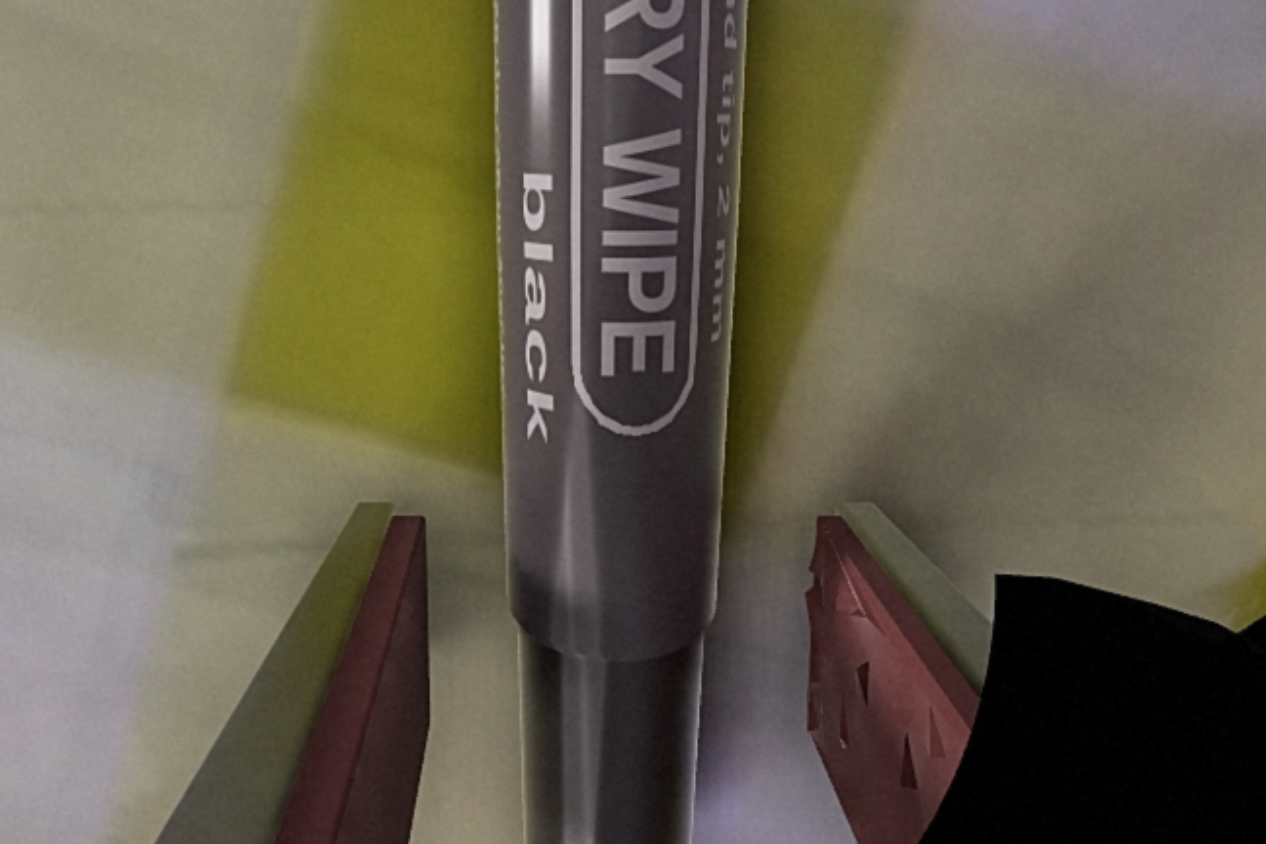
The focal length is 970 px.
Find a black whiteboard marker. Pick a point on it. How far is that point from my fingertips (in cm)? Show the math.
Where the fingertips would meet: pixel (614, 619), depth ≈ 9.0 cm
Black whiteboard marker: pixel (647, 344), depth ≈ 7.3 cm
Ahead = object depth − fingertip depth = 7.3 − 9.0 = -1.7 cm
Right of the fingertips ≈ 0.1 cm
Down from the fingertips ≈ -2.7 cm
Straight-line distance = √(ahead² + right² + down²) = √((-1.7)² + 0.1² + (-2.7)²) = 3.2 cm
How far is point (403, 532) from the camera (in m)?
0.084
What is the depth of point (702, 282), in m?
0.074
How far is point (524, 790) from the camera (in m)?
0.088
